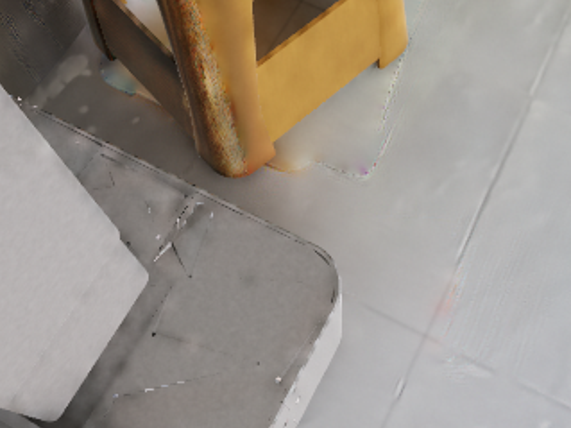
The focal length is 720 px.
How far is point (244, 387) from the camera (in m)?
0.673
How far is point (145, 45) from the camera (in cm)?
92.6
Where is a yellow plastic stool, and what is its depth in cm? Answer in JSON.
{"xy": [213, 72], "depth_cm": 83.6}
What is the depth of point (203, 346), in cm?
69.0
